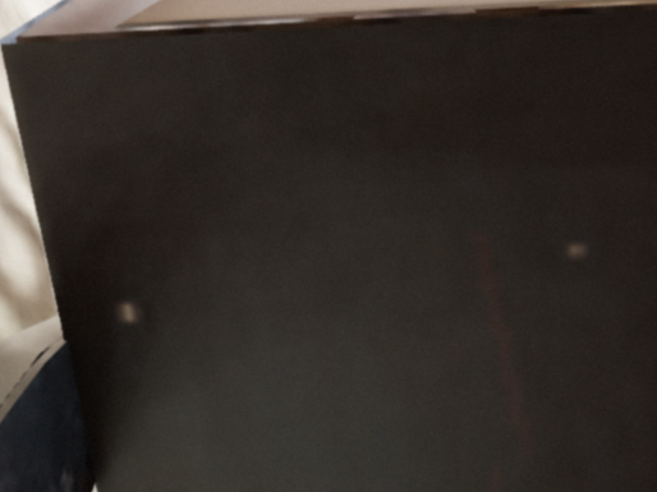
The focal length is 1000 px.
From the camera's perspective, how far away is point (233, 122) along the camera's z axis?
9.4 centimetres

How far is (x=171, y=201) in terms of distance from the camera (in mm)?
98

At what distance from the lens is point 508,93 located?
9.0 cm

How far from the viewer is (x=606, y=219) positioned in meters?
0.10

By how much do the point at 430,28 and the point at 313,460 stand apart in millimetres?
49

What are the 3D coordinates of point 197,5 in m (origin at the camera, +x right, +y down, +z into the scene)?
(-0.012, -0.023, 0.096)

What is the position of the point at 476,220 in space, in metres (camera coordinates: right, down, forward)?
(0.014, -0.002, 0.096)

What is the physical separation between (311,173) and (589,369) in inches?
1.39

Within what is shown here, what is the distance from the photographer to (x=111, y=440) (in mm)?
111

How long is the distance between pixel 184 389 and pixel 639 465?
0.05 metres

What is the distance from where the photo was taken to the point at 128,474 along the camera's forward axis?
112 mm

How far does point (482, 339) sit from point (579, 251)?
13 mm

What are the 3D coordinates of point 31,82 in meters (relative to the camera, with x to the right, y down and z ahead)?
(-0.028, -0.015, 0.094)

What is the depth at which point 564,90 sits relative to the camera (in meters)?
0.09

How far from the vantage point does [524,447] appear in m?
0.11

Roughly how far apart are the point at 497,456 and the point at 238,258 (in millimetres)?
36

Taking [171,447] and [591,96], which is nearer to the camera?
[591,96]

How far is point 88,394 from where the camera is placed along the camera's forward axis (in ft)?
0.35

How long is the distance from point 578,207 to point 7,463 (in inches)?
2.27
